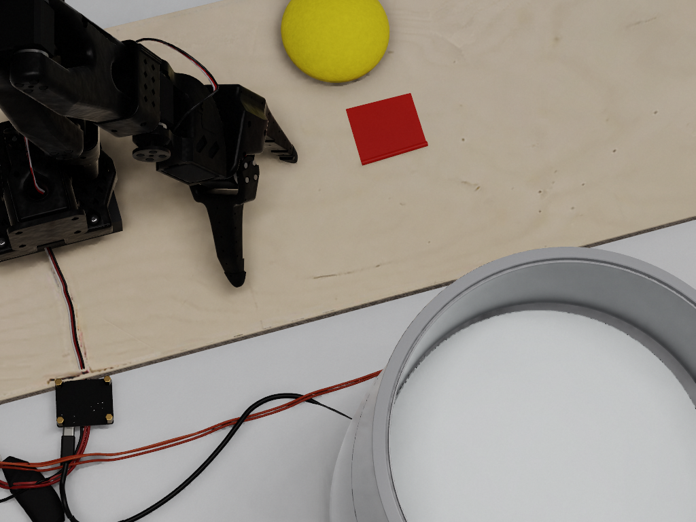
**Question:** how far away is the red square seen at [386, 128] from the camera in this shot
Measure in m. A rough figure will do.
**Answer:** I'd estimate 1.4 metres.

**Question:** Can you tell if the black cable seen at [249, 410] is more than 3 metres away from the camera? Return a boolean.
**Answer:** False

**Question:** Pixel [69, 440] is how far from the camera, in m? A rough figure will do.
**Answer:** It's about 1.4 metres away.

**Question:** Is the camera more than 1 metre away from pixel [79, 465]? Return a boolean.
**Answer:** True

